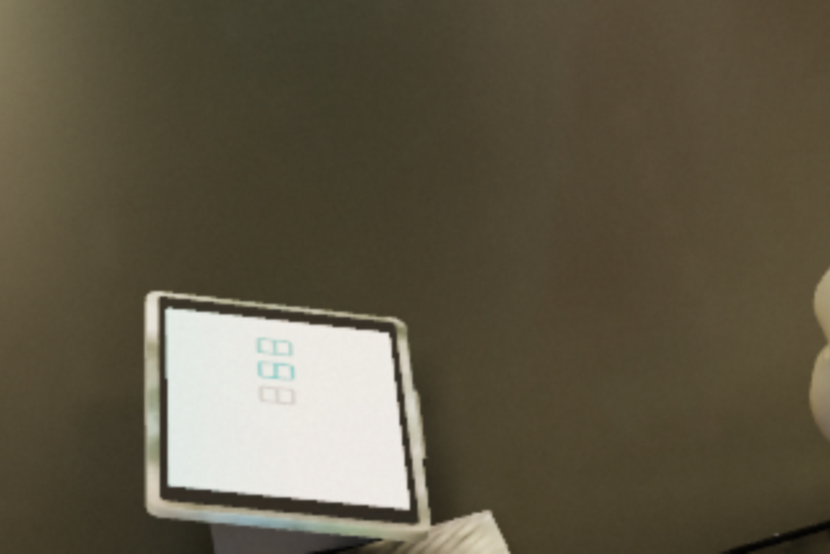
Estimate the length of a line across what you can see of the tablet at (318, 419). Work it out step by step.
True size ≈ 17.3 cm
Edges: (146, 403), (417, 429)
Size in the image = √((417 − 146)² + (429 − 403)²) = 272 px
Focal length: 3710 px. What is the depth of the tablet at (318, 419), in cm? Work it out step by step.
Distance = focal length × true size ÷ size in the image = 3710 × 17.3 ÷ 272 = 236.0 cm
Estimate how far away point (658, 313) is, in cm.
260.4
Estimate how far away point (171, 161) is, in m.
2.829
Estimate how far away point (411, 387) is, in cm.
245.6
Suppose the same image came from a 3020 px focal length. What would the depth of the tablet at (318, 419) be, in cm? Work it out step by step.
Distance = focal length × true size ÷ size in the image = 3020 × 17.3 ÷ 272 = 192.1 cm
